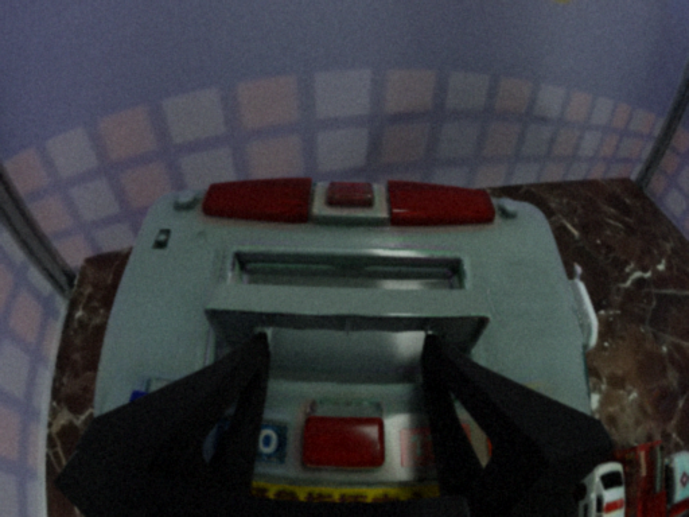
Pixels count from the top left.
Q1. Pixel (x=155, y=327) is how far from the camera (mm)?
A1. I'd say 122 millimetres.

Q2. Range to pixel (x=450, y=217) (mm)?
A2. I'd say 145 millimetres.

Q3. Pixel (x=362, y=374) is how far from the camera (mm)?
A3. Around 129 millimetres.

